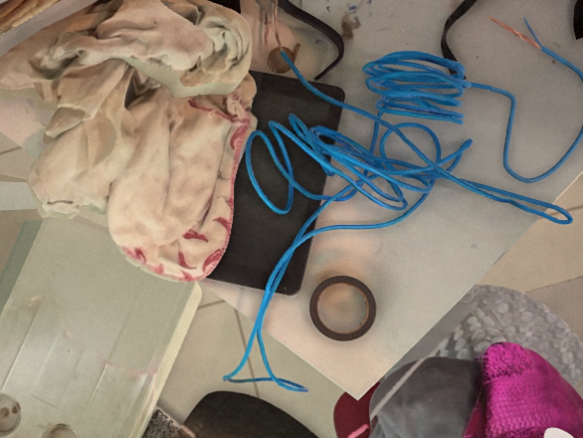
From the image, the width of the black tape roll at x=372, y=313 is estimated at 5.4 centimetres.
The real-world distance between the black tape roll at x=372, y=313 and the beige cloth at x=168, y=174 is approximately 20.7 centimetres.
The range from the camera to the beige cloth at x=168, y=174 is 60.0 centimetres.
